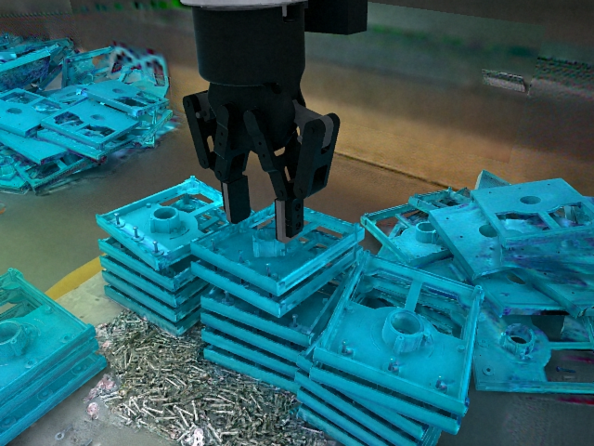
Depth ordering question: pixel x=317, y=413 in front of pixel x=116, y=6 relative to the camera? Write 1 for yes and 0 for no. 1
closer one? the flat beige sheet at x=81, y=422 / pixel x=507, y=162 the flat beige sheet at x=81, y=422
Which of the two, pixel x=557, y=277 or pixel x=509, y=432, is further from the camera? pixel x=557, y=277
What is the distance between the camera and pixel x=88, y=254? 60.6 cm
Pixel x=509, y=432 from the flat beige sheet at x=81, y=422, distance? 33.8 cm
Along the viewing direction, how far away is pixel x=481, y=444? 41.4 cm
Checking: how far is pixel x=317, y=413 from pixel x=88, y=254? 35.0 cm
